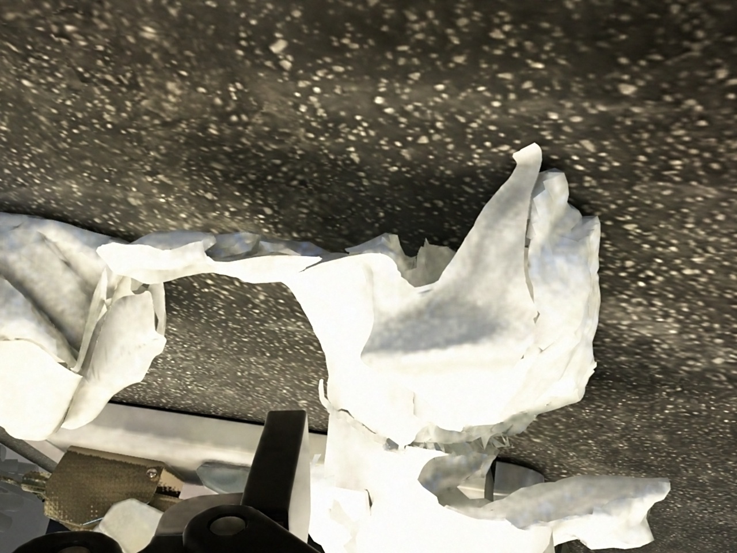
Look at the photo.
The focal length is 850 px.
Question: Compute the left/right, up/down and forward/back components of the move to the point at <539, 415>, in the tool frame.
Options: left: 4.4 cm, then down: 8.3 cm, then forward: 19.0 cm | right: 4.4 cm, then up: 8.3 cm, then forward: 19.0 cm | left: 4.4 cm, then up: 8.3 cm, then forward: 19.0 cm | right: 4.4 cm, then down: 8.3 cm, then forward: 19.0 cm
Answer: right: 4.4 cm, then down: 8.3 cm, then forward: 19.0 cm

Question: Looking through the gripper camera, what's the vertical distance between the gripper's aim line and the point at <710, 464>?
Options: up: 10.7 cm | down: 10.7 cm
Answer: down: 10.7 cm

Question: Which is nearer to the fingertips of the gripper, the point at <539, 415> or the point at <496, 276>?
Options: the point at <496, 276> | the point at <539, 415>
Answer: the point at <496, 276>

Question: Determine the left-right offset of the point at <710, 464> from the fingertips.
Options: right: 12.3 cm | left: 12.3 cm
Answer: right: 12.3 cm

